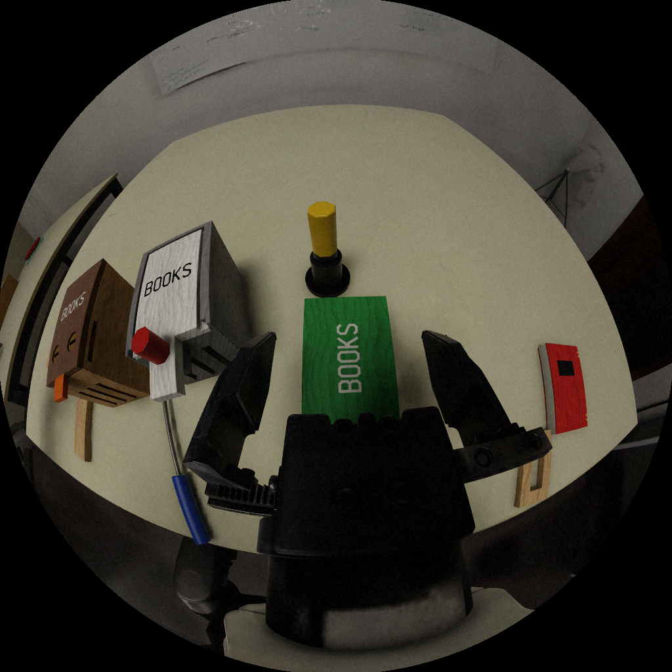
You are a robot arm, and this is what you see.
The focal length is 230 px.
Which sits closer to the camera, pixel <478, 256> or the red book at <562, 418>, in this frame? the red book at <562, 418>
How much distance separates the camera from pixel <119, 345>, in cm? approximately 15.0 cm
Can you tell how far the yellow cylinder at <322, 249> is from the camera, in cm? approximately 17.4 cm
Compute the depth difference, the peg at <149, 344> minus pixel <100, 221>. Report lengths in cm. approximately -27.0 cm
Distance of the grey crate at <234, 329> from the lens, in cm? approximately 16.2 cm
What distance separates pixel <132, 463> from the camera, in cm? approximately 15.1 cm
